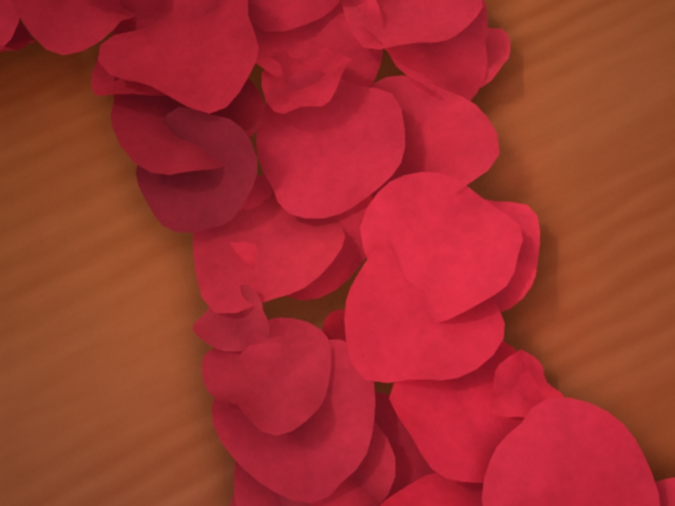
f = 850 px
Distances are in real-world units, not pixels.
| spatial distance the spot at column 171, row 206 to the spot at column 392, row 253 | 5.9 centimeters |
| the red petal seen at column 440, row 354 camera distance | 21.2 centimeters |
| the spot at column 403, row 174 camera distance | 23.4 centimeters |
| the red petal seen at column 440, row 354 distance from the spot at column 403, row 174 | 5.3 centimeters |
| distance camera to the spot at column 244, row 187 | 22.3 centimeters |
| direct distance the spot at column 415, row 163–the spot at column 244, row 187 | 4.8 centimeters |
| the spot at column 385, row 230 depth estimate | 22.0 centimeters |
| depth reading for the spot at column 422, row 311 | 21.8 centimeters |
